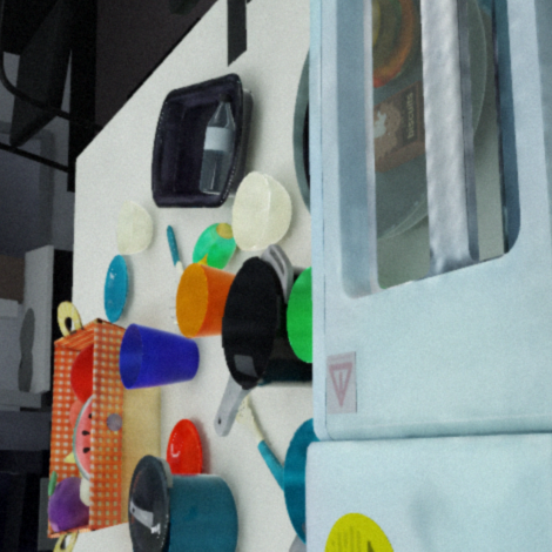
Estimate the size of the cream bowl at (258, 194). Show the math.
Real size ≈ 8.2 cm
Opposite edges: (261, 172), (261, 248)
Size in the image = 248 - 172 = 76 px
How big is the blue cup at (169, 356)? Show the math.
Real size ≈ 10.1 cm
Opposite edges: (120, 356), (199, 356)
Size in the image = 199 - 120 = 79 px
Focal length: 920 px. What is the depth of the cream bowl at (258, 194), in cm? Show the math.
Depth = focal length × real size / size in the image = 920 × 8.2 / 76 = 99.3 cm
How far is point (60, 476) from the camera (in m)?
1.265
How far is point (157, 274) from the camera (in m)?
1.253
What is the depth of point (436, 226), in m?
0.442
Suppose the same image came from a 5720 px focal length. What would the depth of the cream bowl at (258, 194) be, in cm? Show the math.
Depth = focal length × real size / size in the image = 5720 × 8.2 / 76 = 617.2 cm
